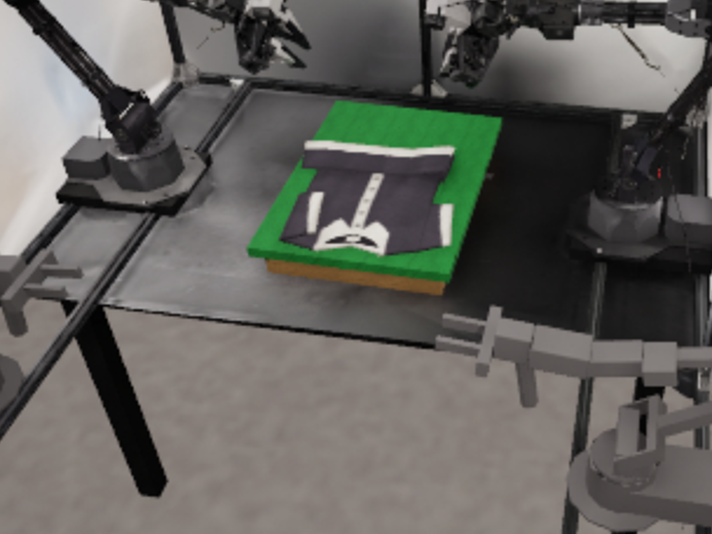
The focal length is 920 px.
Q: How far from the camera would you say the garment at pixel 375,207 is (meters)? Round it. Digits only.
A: 1.7
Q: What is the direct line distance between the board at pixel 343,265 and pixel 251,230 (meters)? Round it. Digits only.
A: 0.3
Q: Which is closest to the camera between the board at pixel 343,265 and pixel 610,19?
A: pixel 610,19
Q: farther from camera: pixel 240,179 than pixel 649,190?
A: yes
